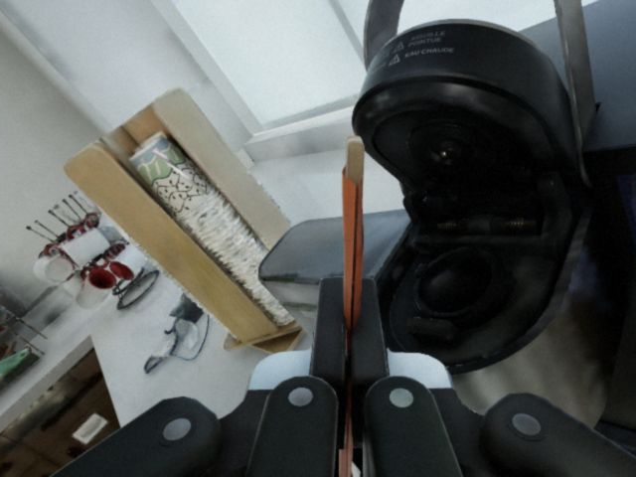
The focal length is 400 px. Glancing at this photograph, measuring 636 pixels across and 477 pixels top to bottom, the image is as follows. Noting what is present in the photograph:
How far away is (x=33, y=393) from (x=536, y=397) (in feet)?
5.79

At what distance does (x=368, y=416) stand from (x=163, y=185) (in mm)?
608

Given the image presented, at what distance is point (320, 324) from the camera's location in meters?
0.09

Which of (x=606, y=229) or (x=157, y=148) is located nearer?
(x=606, y=229)

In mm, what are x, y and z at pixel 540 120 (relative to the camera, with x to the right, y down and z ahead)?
(101, -53, 174)

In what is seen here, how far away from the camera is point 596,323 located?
20.0 centimetres

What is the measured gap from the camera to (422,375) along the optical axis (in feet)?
0.25

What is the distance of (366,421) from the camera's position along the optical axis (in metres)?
0.06

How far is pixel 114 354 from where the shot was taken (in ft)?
4.00

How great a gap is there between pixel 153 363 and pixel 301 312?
2.203 feet

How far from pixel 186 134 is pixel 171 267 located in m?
0.23

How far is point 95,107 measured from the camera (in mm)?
1690

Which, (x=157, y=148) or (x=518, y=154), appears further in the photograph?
(x=157, y=148)

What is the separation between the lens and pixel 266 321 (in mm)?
736

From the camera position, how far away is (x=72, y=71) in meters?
1.64

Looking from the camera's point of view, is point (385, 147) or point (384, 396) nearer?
point (384, 396)

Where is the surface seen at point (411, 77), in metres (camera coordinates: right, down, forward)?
(0.042, -0.073, 0.176)
